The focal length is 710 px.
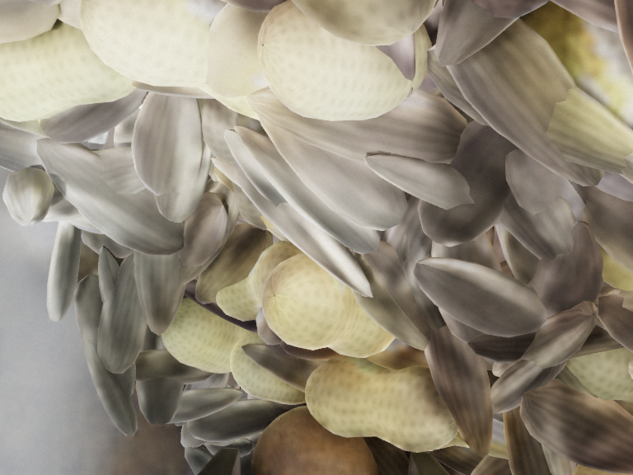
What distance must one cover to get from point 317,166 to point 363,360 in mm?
42

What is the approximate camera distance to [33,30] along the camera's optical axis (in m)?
0.072

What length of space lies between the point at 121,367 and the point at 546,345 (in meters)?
0.067

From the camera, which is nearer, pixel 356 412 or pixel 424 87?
pixel 424 87

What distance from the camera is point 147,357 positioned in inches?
4.80

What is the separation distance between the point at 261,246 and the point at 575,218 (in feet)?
0.151

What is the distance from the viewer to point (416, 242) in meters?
0.081

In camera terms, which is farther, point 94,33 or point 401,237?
point 401,237

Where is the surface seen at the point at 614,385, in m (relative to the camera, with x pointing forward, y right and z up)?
(0.086, 0.036, -0.018)

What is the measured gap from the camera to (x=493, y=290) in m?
0.075

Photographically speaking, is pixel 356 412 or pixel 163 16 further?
pixel 356 412

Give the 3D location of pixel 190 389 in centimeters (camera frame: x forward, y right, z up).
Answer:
(13.3, -2.3, -2.8)

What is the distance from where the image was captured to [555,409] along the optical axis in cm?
8.6

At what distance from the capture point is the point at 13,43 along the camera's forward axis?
0.254 feet

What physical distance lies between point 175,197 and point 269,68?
39mm

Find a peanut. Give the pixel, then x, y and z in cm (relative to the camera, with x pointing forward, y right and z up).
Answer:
(381, 408), at (9.9, 0.9, -2.4)

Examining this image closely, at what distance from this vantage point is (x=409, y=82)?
6.4cm

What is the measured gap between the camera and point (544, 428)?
86 millimetres
